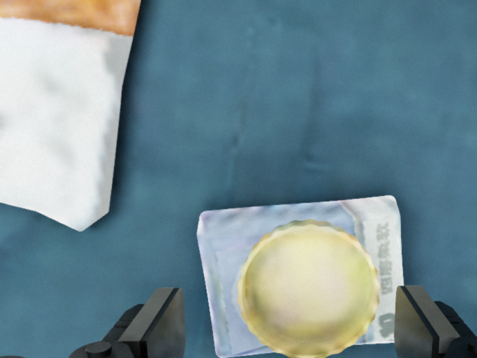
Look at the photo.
Is the pointing axis of your fingers within 3 centimetres of the point at x=145, y=217? Return a boolean. False
How should I move — left/right, up/down — so the gripper aims at the yellow lid? 1.1 centimetres right; 0.3 centimetres up.
Could you tell me how far to the left or right the point at x=92, y=333 is from the fingers? 8.1 centimetres left.
From the gripper's perspective, how far above or below its aim is the point at x=92, y=333? 2.8 centimetres down.
Sideways and up-down adjustment to point the claw at the point at x=175, y=248? 4.5 centimetres left; 0.8 centimetres up.
Question for the scene: gripper goes 7 centimetres ahead in its facing direction — is the point at x=175, y=248 still beyond it? Return a boolean. False
how far do I still have to push forward to be even with the yellow lid 2.3 centimetres.
